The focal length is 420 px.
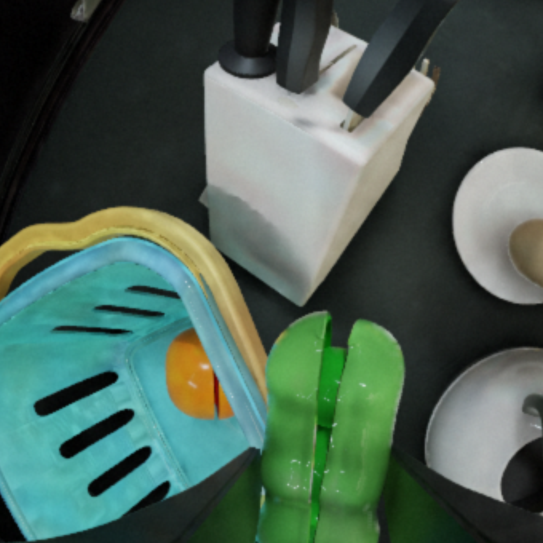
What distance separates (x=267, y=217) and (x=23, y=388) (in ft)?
0.611

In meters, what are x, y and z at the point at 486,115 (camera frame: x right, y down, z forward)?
(0.140, -0.106, 0.242)

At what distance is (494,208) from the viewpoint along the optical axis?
24.0 centimetres

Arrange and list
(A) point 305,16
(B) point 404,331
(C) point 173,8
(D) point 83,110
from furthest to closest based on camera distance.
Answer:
(D) point 83,110, (C) point 173,8, (B) point 404,331, (A) point 305,16

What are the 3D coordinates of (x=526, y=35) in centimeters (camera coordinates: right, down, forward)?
(17.6, -17.3, 23.0)

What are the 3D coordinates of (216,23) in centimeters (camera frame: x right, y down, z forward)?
(-4.6, -19.0, 28.5)

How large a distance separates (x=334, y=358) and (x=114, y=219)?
0.366 feet

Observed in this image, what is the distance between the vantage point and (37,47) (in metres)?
0.277

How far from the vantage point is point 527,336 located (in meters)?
0.239

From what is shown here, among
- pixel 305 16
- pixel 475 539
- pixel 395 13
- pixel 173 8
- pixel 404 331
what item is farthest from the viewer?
pixel 173 8

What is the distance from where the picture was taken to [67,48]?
299mm

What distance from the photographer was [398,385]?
0.293 ft

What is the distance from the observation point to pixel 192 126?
29.1 cm

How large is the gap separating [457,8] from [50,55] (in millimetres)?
326

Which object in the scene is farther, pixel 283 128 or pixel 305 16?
pixel 283 128

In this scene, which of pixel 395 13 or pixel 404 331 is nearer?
pixel 395 13

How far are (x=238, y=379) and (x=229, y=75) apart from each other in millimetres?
111

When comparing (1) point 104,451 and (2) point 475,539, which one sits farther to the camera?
(1) point 104,451

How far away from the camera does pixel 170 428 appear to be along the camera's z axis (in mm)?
300

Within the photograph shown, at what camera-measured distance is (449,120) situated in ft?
0.813

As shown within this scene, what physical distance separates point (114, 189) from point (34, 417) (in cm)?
17.5

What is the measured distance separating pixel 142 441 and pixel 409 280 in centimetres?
22.8

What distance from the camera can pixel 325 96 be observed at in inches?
5.59
